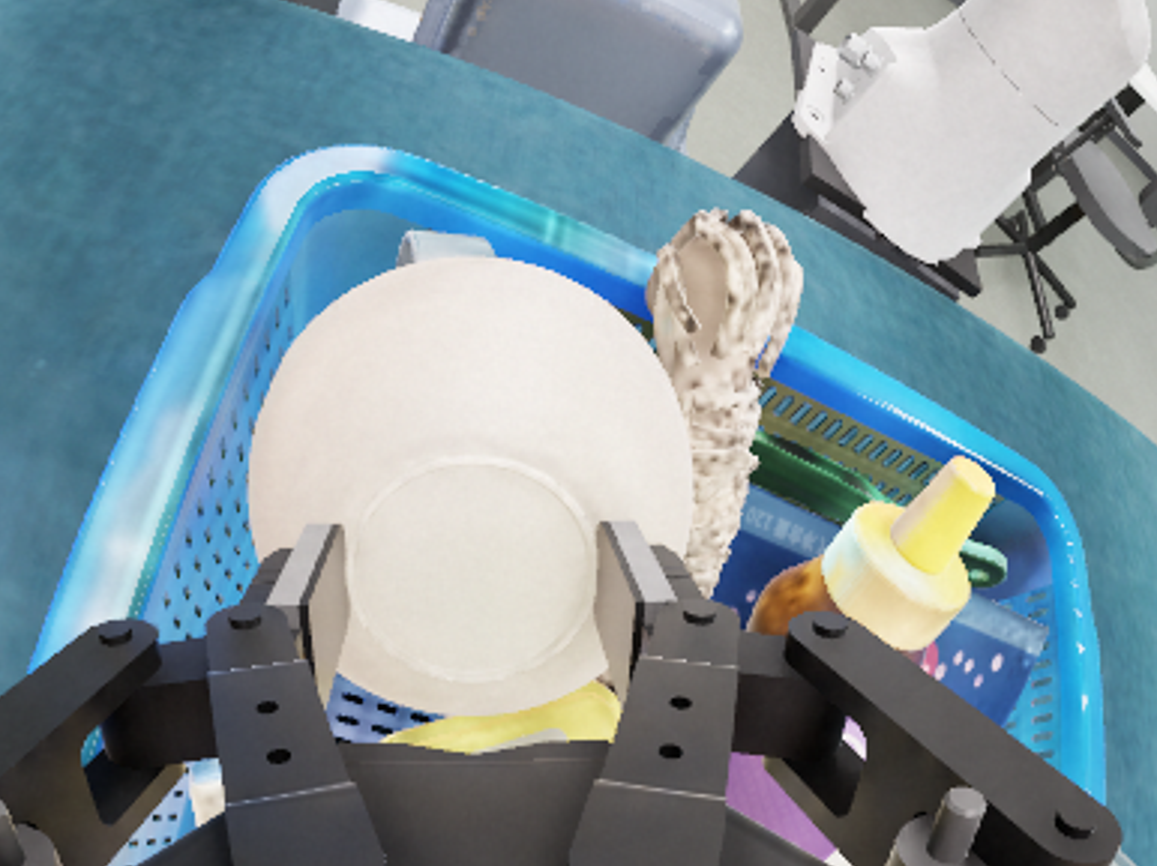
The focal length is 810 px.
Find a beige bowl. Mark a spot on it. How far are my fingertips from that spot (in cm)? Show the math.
Where the fingertips would meet: at (471, 577), depth: about 15.3 cm
Beige bowl: at (418, 441), depth: about 15.1 cm
Forward = object depth - fingertip depth = 15.1 - 15.3 = -0.2 cm
Right of the fingertips: about -1.0 cm
Down from the fingertips: about -2.6 cm
Total distance = sqrt(forward^2 + right^2 + down^2) = sqrt((-0.2)^2 + (-1.0)^2 + (-2.6)^2) = 2.8 cm
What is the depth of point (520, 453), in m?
0.152
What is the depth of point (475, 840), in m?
0.072
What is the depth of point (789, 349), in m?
0.250
